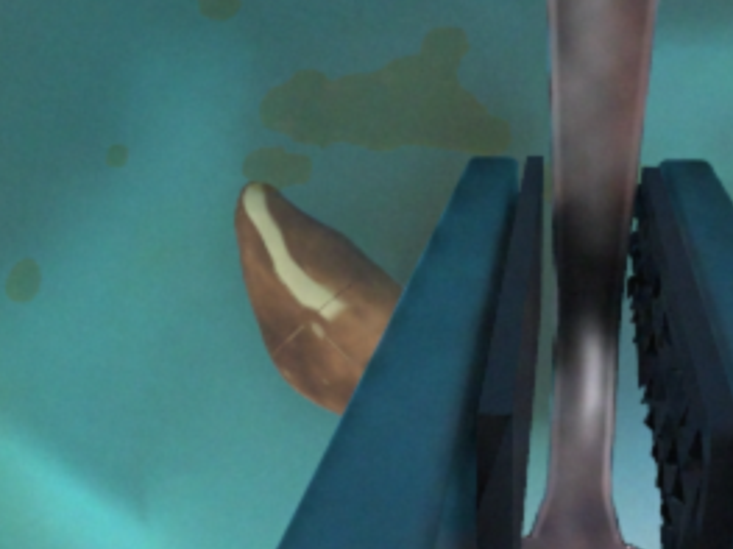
The distance between the camera and the surface at (550,514) comes out to 90 millimetres.
The distance between the camera and the surface at (455,280) comes out to 62 millimetres.
The camera is separated from the surface at (530,235) by 69 millimetres.
Judging by eye, the surface at (472,288) is 61 millimetres from the camera.
The camera sees the surface at (386,360) at a depth of 52 millimetres.
